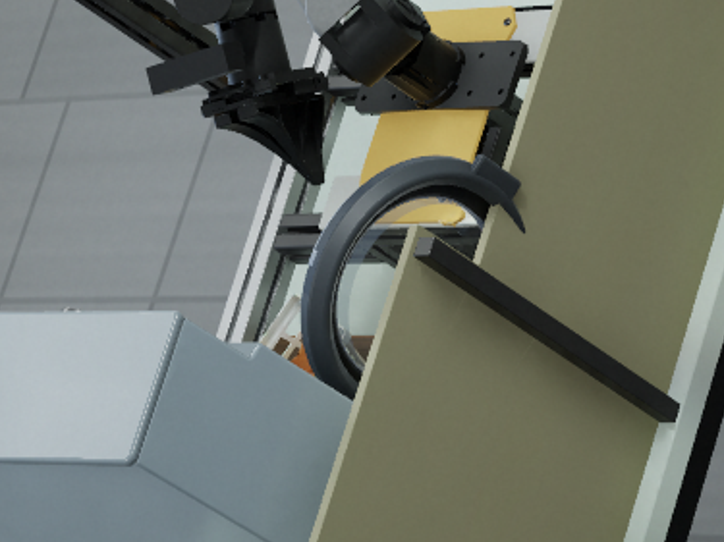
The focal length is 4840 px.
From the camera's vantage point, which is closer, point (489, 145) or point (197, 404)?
point (197, 404)

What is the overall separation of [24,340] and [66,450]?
0.146 meters

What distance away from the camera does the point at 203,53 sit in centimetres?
420.7

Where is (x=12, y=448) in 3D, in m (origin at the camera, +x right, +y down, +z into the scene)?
(-0.302, 0.153, 4.183)

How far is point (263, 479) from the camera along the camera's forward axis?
13.733 feet

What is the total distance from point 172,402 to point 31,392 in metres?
0.154

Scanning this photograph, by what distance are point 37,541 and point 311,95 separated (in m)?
0.489

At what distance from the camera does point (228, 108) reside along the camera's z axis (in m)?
4.259

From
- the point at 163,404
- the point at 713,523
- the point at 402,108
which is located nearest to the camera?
the point at 163,404

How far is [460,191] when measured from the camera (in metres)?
4.331

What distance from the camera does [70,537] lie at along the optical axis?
437.3 centimetres

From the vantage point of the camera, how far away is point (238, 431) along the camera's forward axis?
163.98 inches

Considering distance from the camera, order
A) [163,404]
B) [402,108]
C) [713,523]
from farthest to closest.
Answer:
[713,523]
[402,108]
[163,404]

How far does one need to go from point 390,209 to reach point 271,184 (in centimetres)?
53.9

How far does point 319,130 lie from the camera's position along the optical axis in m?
4.325

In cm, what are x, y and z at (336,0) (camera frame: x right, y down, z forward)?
(-2.3, -25.2, 451.4)

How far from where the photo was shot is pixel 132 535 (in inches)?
169.35

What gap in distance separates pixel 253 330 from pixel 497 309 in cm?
48.4

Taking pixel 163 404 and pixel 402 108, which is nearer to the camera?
pixel 163 404

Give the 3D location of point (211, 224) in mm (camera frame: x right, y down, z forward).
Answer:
(-196, -60, 6313)

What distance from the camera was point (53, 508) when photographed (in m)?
4.296

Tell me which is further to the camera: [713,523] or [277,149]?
[713,523]

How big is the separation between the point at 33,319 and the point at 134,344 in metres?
0.142
